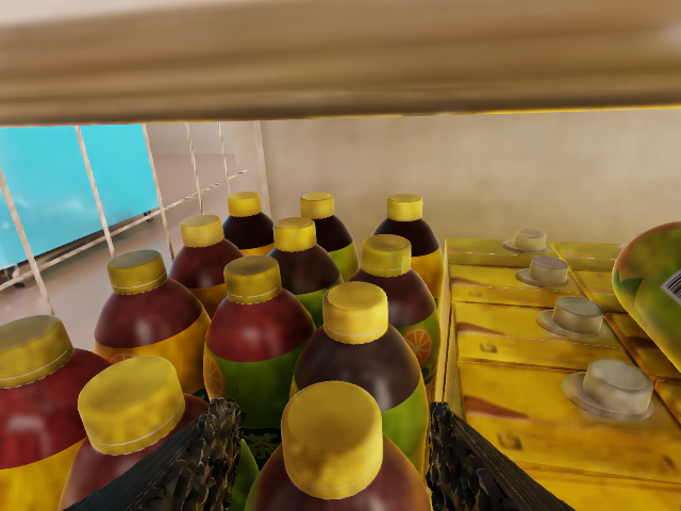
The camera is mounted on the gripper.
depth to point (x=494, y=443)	164 millimeters
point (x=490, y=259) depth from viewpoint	331 millimeters
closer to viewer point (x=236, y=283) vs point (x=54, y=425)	point (x=54, y=425)
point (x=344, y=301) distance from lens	175 millimeters
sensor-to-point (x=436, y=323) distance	246 millimeters
